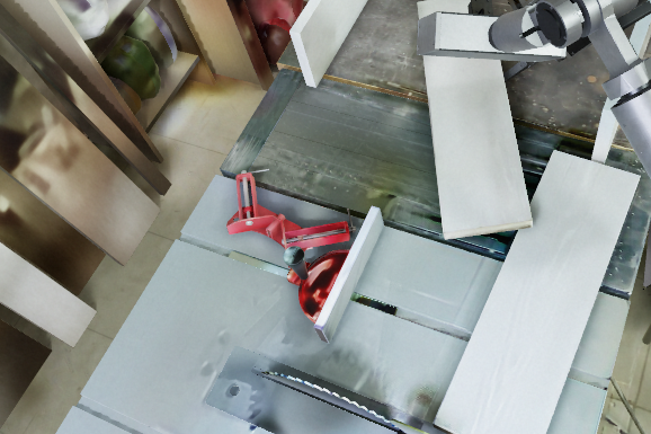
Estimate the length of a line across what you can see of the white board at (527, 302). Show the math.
True span ≈ 12.3 cm
Edge pixels: (492, 289), (585, 324)
Span in the image = √((585 − 492)² + (324 − 289)²) = 99 px
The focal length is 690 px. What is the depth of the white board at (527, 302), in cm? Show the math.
Depth = focal length × true span / span in the image = 690 × 12.3 / 99 = 85.7 cm
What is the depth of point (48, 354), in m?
1.969
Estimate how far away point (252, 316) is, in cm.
95.6
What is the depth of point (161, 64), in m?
2.247
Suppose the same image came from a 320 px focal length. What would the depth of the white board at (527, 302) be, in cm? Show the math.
Depth = focal length × true span / span in the image = 320 × 12.3 / 99 = 39.8 cm
